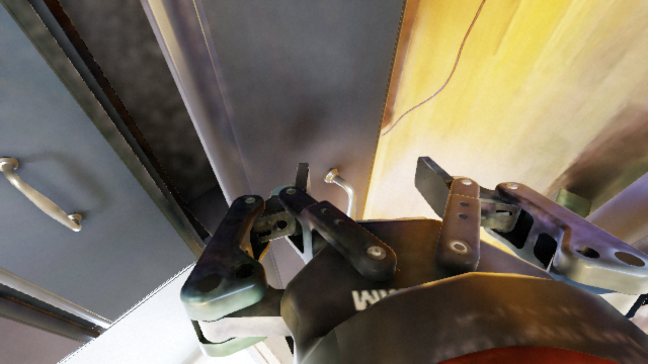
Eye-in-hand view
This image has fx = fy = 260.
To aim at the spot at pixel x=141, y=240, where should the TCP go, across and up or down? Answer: left by 319 mm; down by 203 mm
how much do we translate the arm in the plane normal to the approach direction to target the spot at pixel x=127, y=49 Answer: left by 316 mm; up by 78 mm
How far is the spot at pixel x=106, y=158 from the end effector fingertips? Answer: about 337 mm
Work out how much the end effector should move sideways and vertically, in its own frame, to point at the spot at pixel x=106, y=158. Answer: left by 295 mm; down by 48 mm
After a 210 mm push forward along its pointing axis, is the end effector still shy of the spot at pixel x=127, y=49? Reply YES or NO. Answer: YES
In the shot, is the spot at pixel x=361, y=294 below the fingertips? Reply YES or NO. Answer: YES
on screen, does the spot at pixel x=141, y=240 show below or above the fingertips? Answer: below
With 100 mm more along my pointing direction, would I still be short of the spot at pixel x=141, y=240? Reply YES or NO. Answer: YES
